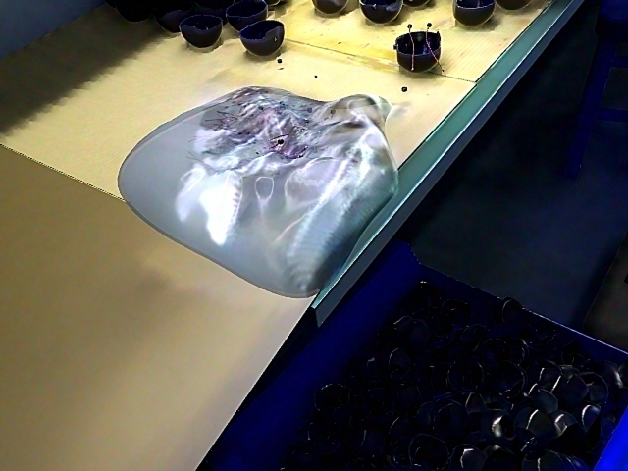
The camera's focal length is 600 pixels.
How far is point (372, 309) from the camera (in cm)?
83.6
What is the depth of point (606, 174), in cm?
169.5
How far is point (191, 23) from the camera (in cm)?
95.1
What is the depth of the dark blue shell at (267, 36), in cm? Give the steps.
Actual span ≈ 6.3 cm
Opposite edges: (243, 45), (284, 31)
Span in the image = √((284 − 243)² + (45 − 31)²) = 43 px
Depth = focal length × actual span ÷ span in the image = 600 × 6.3 ÷ 43 = 87.9 cm
